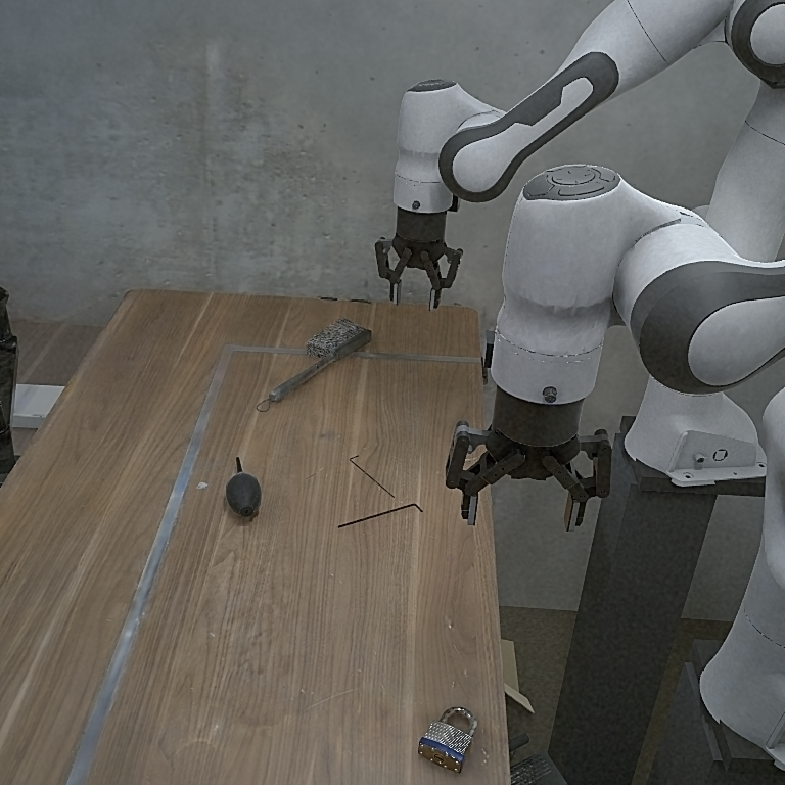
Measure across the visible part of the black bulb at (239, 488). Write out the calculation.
Real size ~ 5.1 cm
Opposite edges: (226, 499), (254, 477)
Apparent size = sqrt((254 - 226)**2 + (499 - 477)**2) = 36 px
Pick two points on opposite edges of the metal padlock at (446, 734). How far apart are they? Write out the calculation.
Real size ~ 5.1 cm
Opposite edges: (429, 726), (472, 746)
Apparent size = sqrt((472 - 429)**2 + (746 - 726)**2) = 47 px
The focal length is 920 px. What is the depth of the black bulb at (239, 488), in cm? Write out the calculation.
Distance from the camera = focal length * real size / apparent size = 920 * 5.1 / 36 = 130.3 cm
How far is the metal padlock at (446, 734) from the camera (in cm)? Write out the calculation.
Distance from the camera = focal length * real size / apparent size = 920 * 5.1 / 47 = 99.8 cm
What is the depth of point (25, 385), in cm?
173.1
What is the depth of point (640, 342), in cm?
65.4
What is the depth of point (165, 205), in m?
1.86
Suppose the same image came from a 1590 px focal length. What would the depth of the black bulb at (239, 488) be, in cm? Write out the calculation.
Distance from the camera = focal length * real size / apparent size = 1590 * 5.1 / 36 = 225.2 cm
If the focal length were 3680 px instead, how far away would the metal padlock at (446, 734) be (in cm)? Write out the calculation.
Distance from the camera = focal length * real size / apparent size = 3680 * 5.1 / 47 = 399.3 cm
